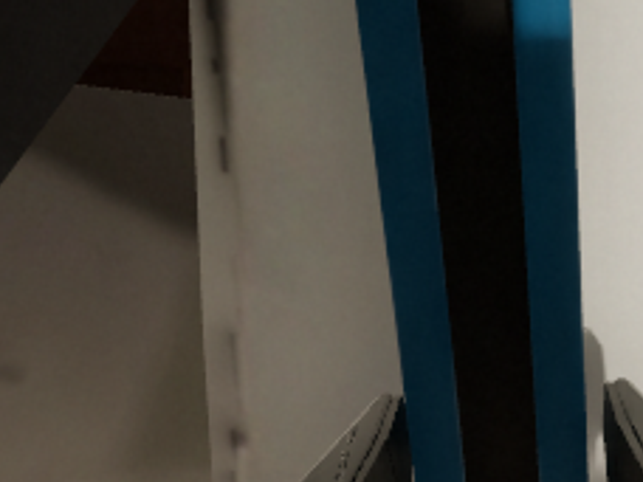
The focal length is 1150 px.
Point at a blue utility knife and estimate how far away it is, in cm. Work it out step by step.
Position in the image: (432, 26)
Opposite edges: (386, 248), (580, 236)
Span in the image = sqrt((580 - 386)^2 + (248 - 236)^2) = 194 px
Real span: about 2.0 cm
Depth = focal length * real span / span in the image = 1150 * 2.0 / 194 = 11.9 cm
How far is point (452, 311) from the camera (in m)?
0.128
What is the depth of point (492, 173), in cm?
11.9
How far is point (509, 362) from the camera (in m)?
0.131
